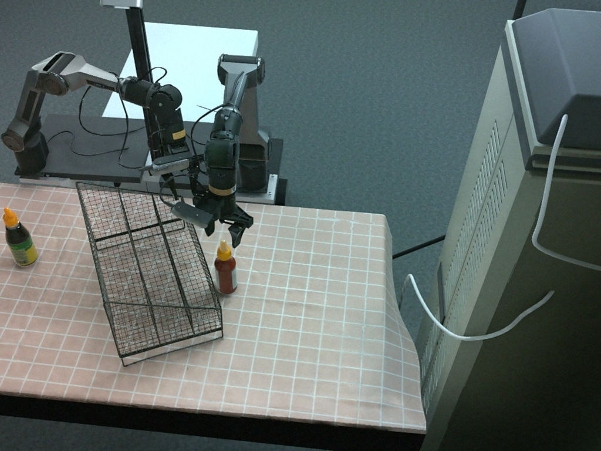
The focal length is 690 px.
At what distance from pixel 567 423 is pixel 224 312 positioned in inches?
32.05

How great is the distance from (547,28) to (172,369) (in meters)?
1.000

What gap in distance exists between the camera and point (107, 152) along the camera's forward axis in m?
1.863

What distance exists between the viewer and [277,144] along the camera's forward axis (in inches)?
108.22

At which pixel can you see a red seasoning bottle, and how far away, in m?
(225, 283), 1.592 m

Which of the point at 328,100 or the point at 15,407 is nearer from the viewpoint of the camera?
the point at 15,407

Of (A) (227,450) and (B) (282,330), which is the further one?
(A) (227,450)

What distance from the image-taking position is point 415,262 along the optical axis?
8.813 feet

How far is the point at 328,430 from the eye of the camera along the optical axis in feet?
4.697

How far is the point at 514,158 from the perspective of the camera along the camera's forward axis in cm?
106.7

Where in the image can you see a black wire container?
(152, 313)

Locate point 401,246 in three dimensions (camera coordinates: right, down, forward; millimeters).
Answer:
(401, 83, 2739)

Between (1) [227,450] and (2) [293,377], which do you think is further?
(1) [227,450]

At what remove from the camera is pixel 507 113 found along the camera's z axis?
1.134 m

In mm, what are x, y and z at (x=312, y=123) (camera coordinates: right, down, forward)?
(57, -479, 3231)

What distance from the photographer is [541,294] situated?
3.975 feet

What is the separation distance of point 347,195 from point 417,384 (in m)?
1.485

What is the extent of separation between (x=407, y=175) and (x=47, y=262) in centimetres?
175.2

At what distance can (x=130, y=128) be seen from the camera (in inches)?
77.51
